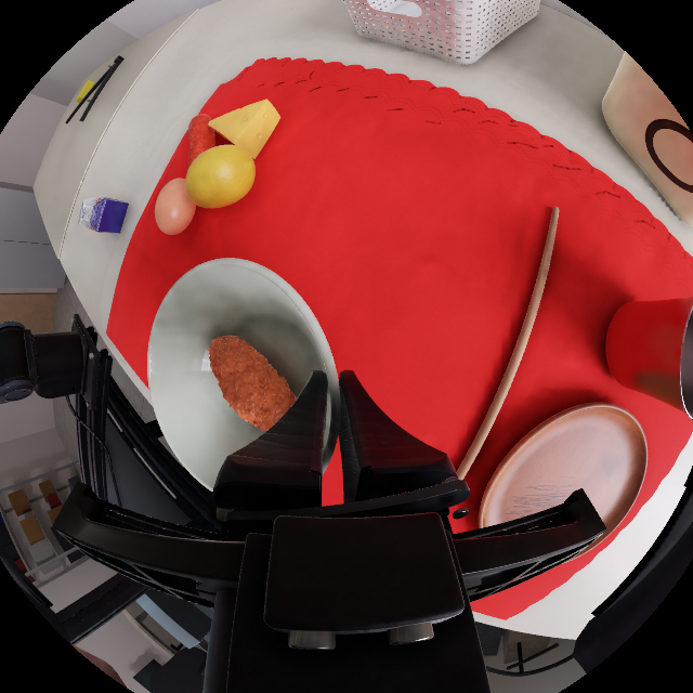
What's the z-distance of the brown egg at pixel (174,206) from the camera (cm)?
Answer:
Somewhere near 19.3 cm.
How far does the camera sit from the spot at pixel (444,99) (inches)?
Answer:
5.9 in from the camera.
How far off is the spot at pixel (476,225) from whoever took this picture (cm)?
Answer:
About 16.0 cm from the camera.
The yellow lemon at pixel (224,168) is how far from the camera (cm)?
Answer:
16.3 cm or so.
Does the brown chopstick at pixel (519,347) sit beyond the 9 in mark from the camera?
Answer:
no
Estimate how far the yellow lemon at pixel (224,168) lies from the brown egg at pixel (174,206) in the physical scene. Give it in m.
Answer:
That's roughly 0.070 m.
